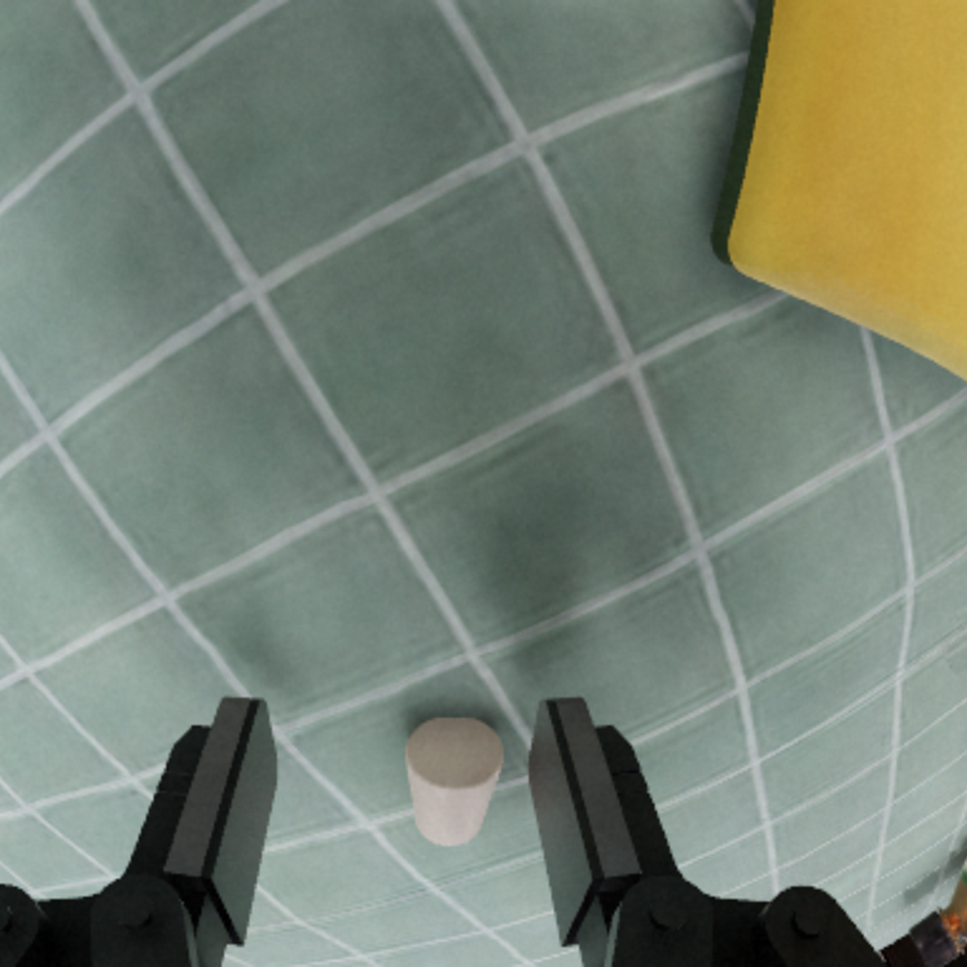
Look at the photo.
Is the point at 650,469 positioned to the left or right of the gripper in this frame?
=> Right
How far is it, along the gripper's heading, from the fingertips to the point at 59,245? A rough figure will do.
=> 1 in
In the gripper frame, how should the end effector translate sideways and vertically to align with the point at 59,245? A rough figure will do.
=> Left 2 in / up 3 in
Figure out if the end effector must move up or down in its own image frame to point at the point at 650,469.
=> Up
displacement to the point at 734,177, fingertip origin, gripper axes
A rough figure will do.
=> Right 2 in / up 4 in / forward 1 in
